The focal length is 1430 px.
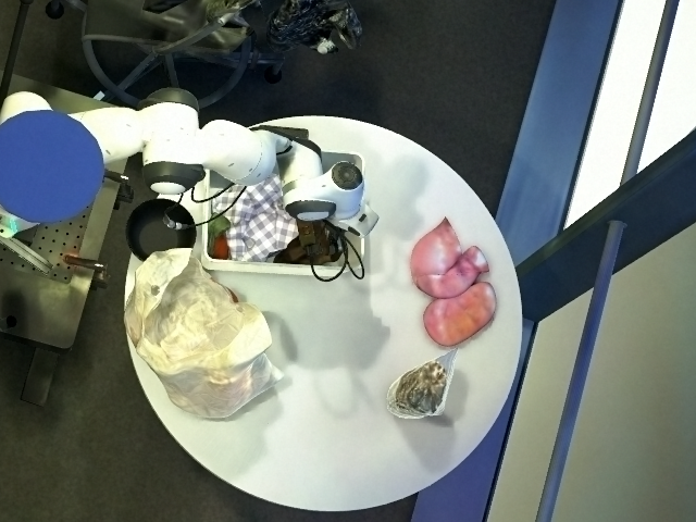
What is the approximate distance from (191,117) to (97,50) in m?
1.598

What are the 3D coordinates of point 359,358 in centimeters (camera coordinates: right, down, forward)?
(2.8, 23.8, 350.2)

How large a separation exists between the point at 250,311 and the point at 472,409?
670mm

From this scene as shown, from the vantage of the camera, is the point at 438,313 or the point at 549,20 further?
the point at 549,20

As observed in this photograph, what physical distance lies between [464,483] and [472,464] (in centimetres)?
6.1

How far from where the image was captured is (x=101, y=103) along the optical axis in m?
3.439

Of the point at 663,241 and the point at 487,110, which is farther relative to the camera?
the point at 487,110

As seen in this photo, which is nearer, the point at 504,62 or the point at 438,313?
the point at 438,313

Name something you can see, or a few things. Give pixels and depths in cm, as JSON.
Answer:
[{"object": "white plastic bag", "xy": [232, 369], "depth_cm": 314.8}, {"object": "office stool", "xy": [216, 42], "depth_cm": 372.0}, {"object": "white organization bin", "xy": [226, 264], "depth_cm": 338.3}]

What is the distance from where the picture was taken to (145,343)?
3.226 metres

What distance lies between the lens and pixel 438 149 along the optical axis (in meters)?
4.539

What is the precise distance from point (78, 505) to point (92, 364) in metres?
0.398

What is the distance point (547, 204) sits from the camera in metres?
4.555

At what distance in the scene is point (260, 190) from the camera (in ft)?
11.344

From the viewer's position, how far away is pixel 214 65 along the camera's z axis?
443.5 cm

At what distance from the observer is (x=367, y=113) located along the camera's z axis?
4.513m

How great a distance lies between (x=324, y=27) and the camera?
3.653 meters

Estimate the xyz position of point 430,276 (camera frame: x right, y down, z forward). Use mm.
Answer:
(204, 39, 3565)
